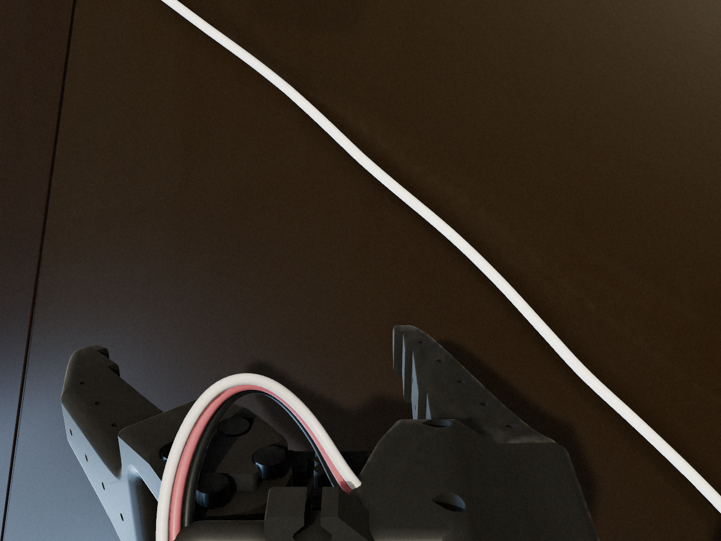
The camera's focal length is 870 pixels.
> depth of the white cable at (547, 332)
(Unit: inches)
Looks like 9.7 inches.
> Please compute the straight-line distance between the white cable at (547, 332) and the spot at (56, 360). (Unit: inches)
~8.5 inches
> In this picture, how far from the camera is the spot at (615, 227) in inches?
The depth is 9.7 inches.
> How far is the spot at (244, 488) from where the picture was taken in inches?
4.9 inches, roughly.
> farther from camera: the spot at (56, 360) or the spot at (651, 247)?
My answer is the spot at (56, 360).
